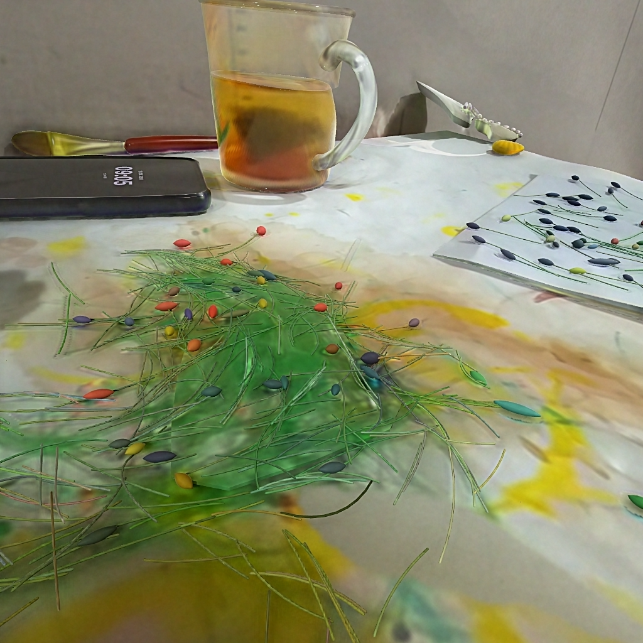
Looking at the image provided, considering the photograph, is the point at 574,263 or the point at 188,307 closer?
the point at 188,307

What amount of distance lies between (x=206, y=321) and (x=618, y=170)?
89.1 centimetres

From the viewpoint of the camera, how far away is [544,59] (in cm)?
59.5

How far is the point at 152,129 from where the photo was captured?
1.230ft

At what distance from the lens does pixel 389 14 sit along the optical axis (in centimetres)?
44.6

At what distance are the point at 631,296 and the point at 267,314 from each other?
0.151m

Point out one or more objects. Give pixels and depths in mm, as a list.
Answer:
- black phone (73, 192): 250 mm
- paintbrush (137, 145): 354 mm

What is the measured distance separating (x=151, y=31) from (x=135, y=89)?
0.040 m

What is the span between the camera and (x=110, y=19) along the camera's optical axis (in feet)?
1.078

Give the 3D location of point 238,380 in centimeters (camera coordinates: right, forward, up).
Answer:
(-2.4, 14.1, -1.7)

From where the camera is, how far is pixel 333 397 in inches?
5.45

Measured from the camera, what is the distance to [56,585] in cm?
8.9

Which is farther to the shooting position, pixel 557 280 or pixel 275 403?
pixel 557 280

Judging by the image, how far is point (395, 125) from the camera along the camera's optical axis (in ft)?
1.673

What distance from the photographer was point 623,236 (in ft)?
0.899

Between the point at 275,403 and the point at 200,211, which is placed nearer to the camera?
the point at 275,403

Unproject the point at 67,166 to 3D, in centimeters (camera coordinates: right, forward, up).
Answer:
(-14.6, 28.4, 9.0)

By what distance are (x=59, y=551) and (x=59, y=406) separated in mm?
46
